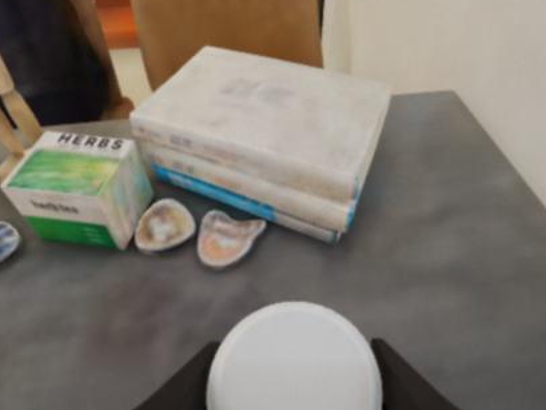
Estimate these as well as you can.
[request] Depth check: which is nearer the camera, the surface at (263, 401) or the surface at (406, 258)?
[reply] the surface at (263, 401)
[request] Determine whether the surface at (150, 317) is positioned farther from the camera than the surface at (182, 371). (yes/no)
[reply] yes
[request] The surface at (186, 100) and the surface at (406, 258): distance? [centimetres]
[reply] 27.1 cm
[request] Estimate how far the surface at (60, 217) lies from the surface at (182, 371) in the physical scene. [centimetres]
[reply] 32.3 cm
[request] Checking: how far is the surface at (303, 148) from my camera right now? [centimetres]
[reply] 36.2 cm
